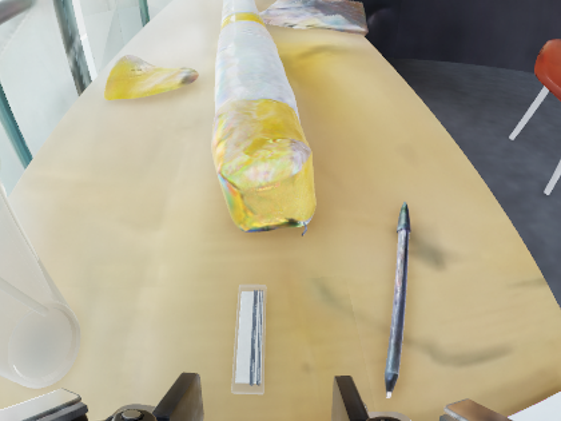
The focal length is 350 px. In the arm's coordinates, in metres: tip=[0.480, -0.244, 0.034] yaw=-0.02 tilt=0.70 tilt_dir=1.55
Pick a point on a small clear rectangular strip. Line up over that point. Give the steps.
Small clear rectangular strip: at (246, 364)
Where the gripper would land: (272, 418)
Offset right in the picture ≈ -0.014 m
Offset up in the picture ≈ 0.028 m
Picture right, in the arm's axes = (cos(yaw), sin(yaw)) = (cos(-0.02), sin(-0.02)) = (1.000, -0.020)
Picture up, in the arm's axes = (-sin(yaw), cos(yaw)) = (0.020, 1.000)
Move = offset right * picture right + offset up * picture up = -0.014 * (1.000, -0.020) + 0.028 * (0.020, 1.000) = (-0.013, 0.028) m
Target = tip + move = (0.480, -0.244) + (-0.013, 0.028) = (0.467, -0.216) m
Length of the move = sqrt((-0.013)^2 + 0.028^2) = 0.031 m
Already lined up (within 0.02 m)? 0.031 >= 0.02, so no
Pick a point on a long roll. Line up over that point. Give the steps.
Long roll: at (263, 153)
Where the gripper would land: (272, 418)
Offset right in the picture ≈ -0.008 m
Offset up in the picture ≈ 0.133 m
Picture right, in the arm's axes = (cos(yaw), sin(yaw)) = (cos(-0.02), sin(-0.02)) = (1.000, -0.020)
Picture up, in the arm's axes = (-sin(yaw), cos(yaw)) = (0.020, 1.000)
Move = offset right * picture right + offset up * picture up = -0.008 * (1.000, -0.020) + 0.133 * (0.020, 1.000) = (-0.005, 0.133) m
Target = tip + move = (0.480, -0.244) + (-0.005, 0.133) = (0.475, -0.111) m
Length of the move = sqrt((-0.005)^2 + 0.133^2) = 0.133 m
Already lined up (within 0.02 m)? 0.133 >= 0.02, so no
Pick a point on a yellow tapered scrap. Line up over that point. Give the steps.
Yellow tapered scrap: at (142, 74)
Where the gripper would land: (272, 418)
Offset right in the picture ≈ -0.185 m
Offset up in the picture ≈ 0.371 m
Picture right, in the arm's axes = (cos(yaw), sin(yaw)) = (cos(-0.02), sin(-0.02)) = (1.000, -0.020)
Picture up, in the arm's axes = (-sin(yaw), cos(yaw)) = (0.020, 1.000)
Move = offset right * picture right + offset up * picture up = -0.185 * (1.000, -0.020) + 0.371 * (0.020, 1.000) = (-0.178, 0.375) m
Target = tip + move = (0.480, -0.244) + (-0.178, 0.375) = (0.302, 0.131) m
Length of the move = sqrt((-0.178)^2 + 0.375^2) = 0.415 m
Already lined up (within 0.02 m)? 0.415 >= 0.02, so no
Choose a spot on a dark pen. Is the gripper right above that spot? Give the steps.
Dark pen: at (404, 234)
Where the gripper would land: (272, 418)
Offset right in the picture ≈ 0.086 m
Offset up in the picture ≈ 0.115 m
Picture right, in the arm's axes = (cos(yaw), sin(yaw)) = (cos(-0.02), sin(-0.02)) = (1.000, -0.020)
Picture up, in the arm's axes = (-sin(yaw), cos(yaw)) = (0.020, 1.000)
Move = offset right * picture right + offset up * picture up = 0.086 * (1.000, -0.020) + 0.115 * (0.020, 1.000) = (0.088, 0.113) m
Target = tip + move = (0.480, -0.244) + (0.088, 0.113) = (0.568, -0.131) m
Length of the move = sqrt(0.088^2 + 0.113^2) = 0.143 m
Lined up (within 0.02 m)? 0.143 >= 0.02, so no
